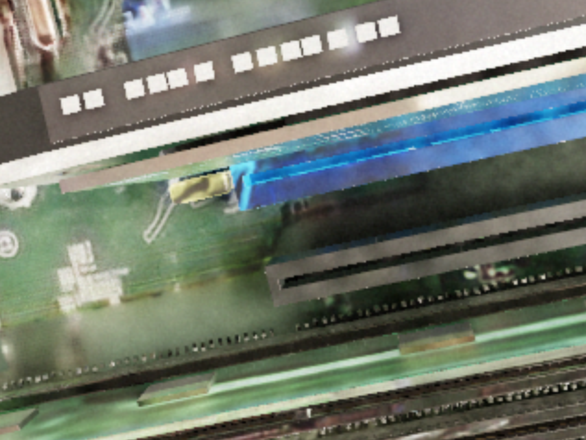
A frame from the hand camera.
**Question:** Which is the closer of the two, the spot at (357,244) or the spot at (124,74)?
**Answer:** the spot at (124,74)

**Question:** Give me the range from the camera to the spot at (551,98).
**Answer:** approximately 153 mm

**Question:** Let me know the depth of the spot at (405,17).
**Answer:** approximately 98 mm

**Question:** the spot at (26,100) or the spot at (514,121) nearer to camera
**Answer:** the spot at (26,100)

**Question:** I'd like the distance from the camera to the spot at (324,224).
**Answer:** approximately 171 mm

